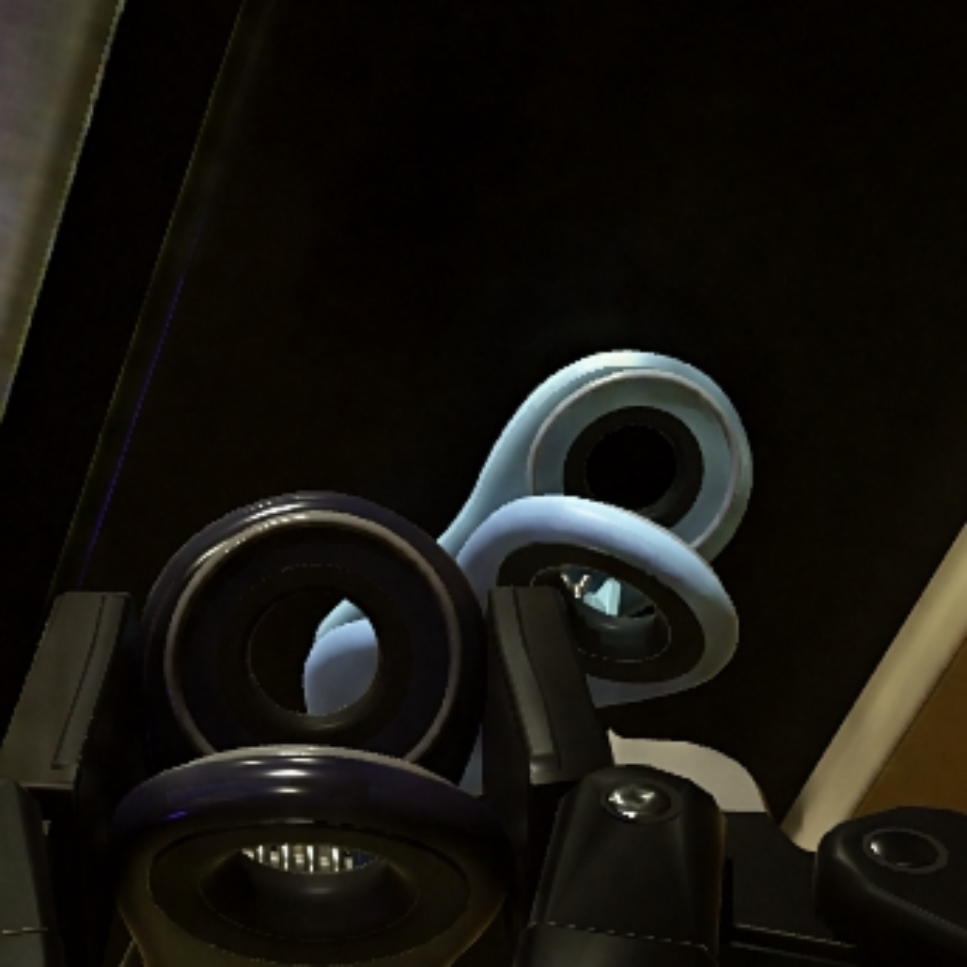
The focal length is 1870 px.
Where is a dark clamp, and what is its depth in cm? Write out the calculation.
Pixel: (246, 903)
Edges: (124, 795), (490, 808)
Size in the image = √((490 − 124)² + (808 − 795)²) = 366 px
Actual size ≈ 2.8 cm
Depth = focal length × actual size / size in the image = 1870 × 2.8 / 366 = 14.3 cm
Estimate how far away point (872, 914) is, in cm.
12.5
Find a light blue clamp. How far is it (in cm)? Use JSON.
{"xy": [537, 528], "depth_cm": 21.6}
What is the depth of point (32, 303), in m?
0.256
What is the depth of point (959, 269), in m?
0.234
